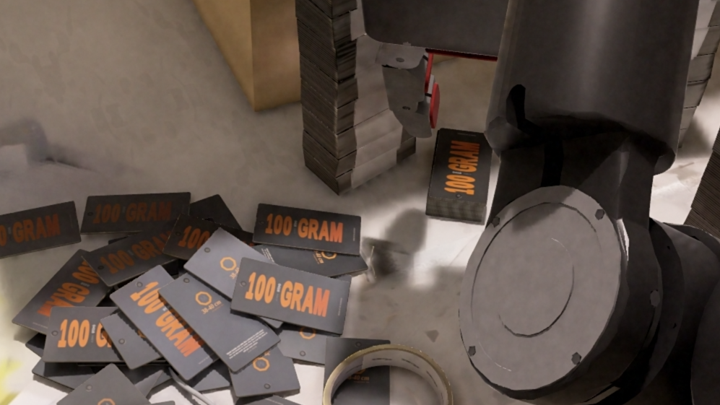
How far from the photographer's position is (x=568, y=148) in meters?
0.333

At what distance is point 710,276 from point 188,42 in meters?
0.792

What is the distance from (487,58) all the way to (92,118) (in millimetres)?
464

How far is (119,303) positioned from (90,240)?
0.116 meters

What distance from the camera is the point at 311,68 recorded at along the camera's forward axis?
81.7cm

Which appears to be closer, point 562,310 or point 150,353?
point 562,310

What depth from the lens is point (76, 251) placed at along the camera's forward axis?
83.0 centimetres

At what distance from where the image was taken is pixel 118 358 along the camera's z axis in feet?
2.445

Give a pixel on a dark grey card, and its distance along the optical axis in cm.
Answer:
(328, 237), 84.8 cm

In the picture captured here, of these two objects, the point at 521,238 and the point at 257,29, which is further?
the point at 257,29

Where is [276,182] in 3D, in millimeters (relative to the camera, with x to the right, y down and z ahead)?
(-75, -18, 904)

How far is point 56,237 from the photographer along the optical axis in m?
0.851

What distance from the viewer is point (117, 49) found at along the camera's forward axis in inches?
40.64

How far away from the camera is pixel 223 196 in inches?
35.05

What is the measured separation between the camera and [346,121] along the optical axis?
83.4 centimetres

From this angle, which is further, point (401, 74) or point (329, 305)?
point (329, 305)

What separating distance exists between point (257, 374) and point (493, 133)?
44.7cm

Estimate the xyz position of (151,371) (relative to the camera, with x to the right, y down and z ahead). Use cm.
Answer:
(-15.7, 12.7, 75.2)
